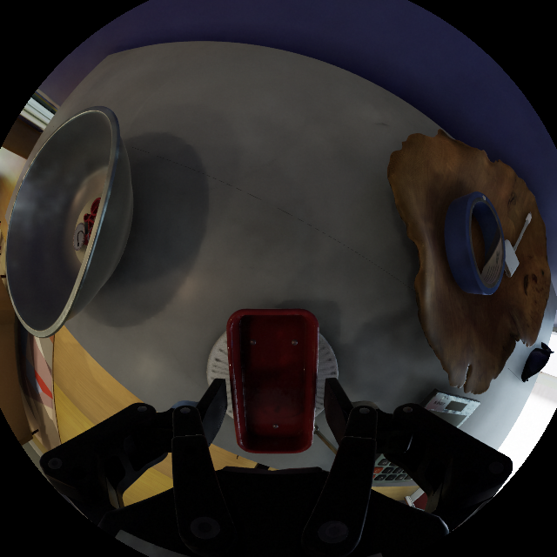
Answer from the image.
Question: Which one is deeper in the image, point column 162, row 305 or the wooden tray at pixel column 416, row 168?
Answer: point column 162, row 305

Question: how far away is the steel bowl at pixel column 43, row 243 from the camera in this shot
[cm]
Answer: 12.8 cm

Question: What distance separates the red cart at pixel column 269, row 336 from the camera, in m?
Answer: 0.124 m

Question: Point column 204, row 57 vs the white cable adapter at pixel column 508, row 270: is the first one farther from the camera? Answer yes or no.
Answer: yes

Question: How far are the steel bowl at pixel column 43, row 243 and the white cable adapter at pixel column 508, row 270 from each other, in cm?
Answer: 53.6 cm

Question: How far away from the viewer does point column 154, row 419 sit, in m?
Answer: 0.063 m

